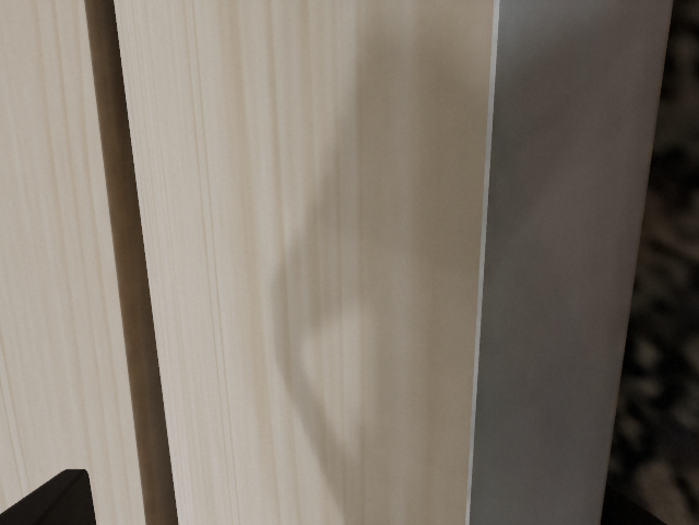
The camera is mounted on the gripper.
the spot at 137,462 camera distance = 0.301 metres
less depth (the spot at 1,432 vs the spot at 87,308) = the spot at 87,308
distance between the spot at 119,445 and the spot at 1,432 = 0.096 metres
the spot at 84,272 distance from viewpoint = 0.281 metres
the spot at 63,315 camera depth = 0.300 metres
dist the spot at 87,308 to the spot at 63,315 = 0.018 metres
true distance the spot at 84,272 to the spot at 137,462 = 0.070 metres
